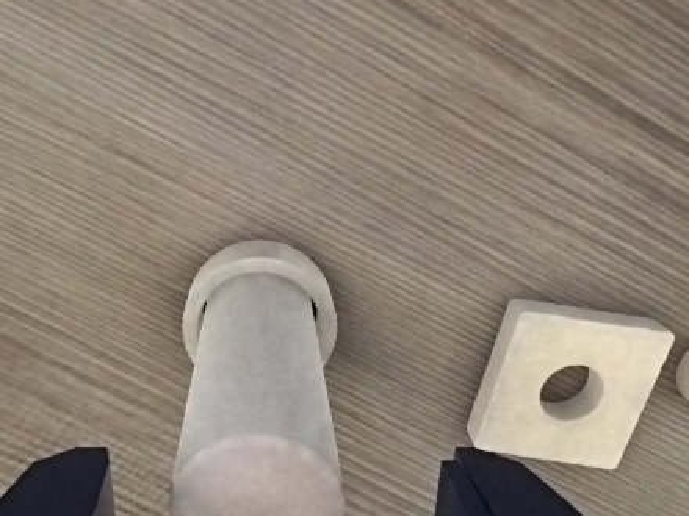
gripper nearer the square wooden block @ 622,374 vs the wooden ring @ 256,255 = The wooden ring
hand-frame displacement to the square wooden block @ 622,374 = 9.9 cm to the right / 1.9 cm down / 7.5 cm forward
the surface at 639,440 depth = 21.2 cm
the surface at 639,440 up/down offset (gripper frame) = 4.8 cm down
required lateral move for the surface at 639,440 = Right
